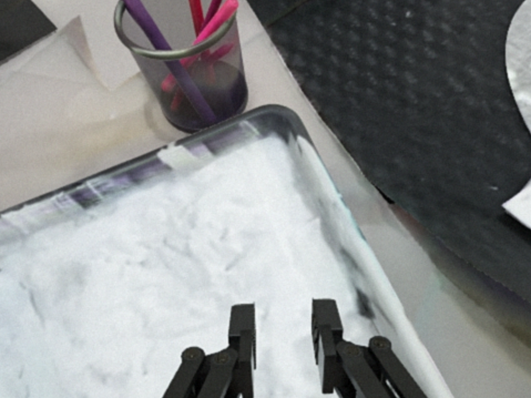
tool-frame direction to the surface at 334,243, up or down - Down.
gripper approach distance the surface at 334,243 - 13.4 centimetres.
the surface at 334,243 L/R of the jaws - Right.
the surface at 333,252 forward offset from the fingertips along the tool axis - 12.9 centimetres.
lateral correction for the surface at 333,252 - Right.
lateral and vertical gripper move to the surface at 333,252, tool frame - Right: 4.1 centimetres, down: 5.6 centimetres.
